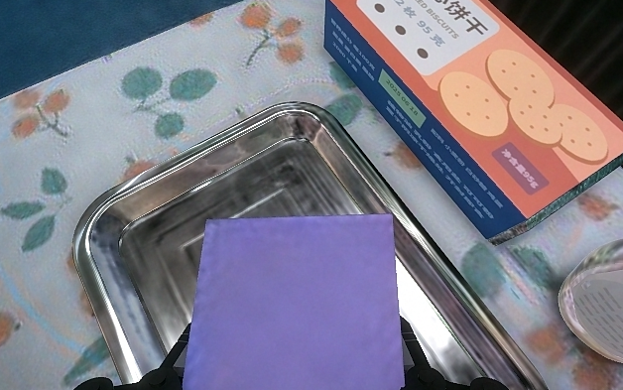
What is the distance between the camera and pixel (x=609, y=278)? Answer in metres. ~0.178m
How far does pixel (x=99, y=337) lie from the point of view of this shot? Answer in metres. ~0.222m
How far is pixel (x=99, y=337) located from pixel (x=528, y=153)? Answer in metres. ~0.271m
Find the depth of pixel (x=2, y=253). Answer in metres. ~0.243m
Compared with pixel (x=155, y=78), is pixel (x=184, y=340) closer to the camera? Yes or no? yes
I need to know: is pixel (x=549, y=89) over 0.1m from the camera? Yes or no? yes
